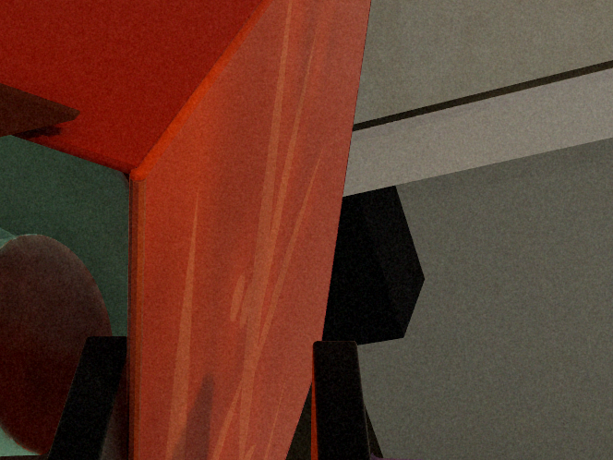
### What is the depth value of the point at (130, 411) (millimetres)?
approximately 149 mm

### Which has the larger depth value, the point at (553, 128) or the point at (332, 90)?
the point at (553, 128)

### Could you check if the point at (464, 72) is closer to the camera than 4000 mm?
yes

